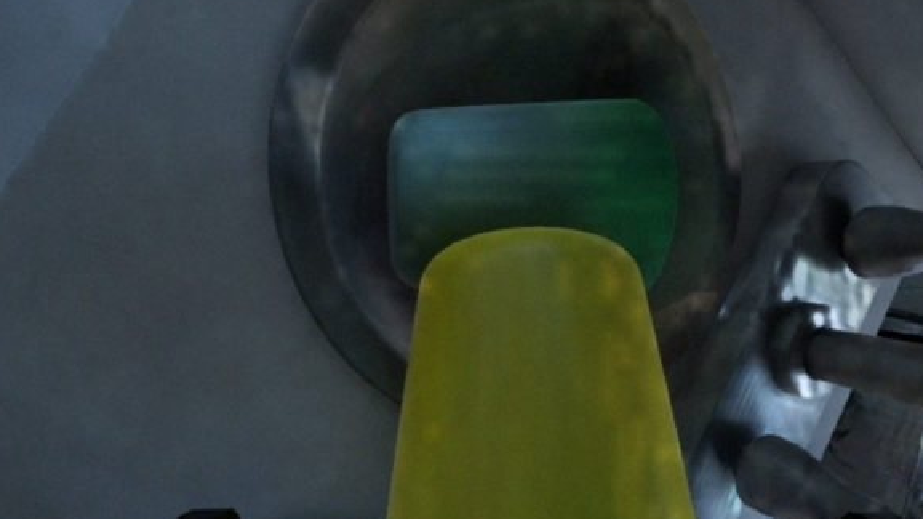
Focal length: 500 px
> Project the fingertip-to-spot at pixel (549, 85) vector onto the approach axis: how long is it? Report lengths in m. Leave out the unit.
0.151
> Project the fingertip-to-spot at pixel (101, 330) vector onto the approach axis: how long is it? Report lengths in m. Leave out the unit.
0.038
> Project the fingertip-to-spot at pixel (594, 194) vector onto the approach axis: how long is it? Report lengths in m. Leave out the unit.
0.080
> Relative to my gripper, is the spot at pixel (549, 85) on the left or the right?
right
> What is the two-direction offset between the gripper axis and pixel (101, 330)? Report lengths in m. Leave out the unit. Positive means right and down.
(-0.099, -0.017)
